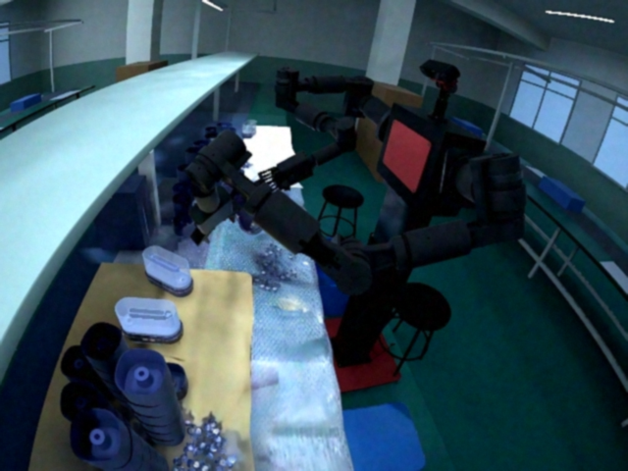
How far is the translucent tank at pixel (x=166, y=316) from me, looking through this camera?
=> 64.6 cm.
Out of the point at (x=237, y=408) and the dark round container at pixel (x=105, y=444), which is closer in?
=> The dark round container at pixel (x=105, y=444).
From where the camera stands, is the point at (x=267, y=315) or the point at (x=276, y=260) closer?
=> The point at (x=267, y=315).
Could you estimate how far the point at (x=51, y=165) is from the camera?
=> 34.1 cm.
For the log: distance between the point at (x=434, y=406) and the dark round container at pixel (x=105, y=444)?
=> 155.4 cm.
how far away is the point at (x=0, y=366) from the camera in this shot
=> 11.9 cm.
